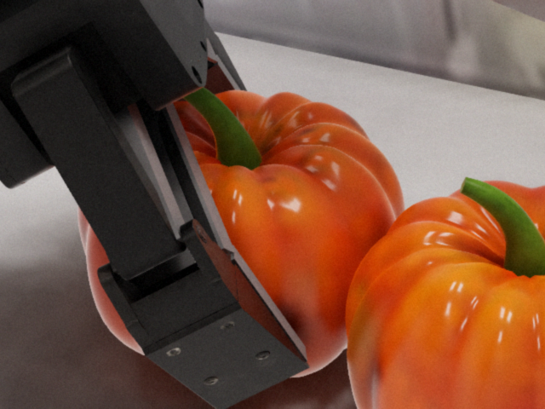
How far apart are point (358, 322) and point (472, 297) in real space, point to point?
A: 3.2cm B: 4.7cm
A
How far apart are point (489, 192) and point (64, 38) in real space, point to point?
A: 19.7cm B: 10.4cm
B
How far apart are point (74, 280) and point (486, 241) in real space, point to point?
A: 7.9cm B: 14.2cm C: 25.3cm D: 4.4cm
B
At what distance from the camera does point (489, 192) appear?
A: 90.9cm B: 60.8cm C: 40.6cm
C
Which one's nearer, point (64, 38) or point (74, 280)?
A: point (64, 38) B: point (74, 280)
A
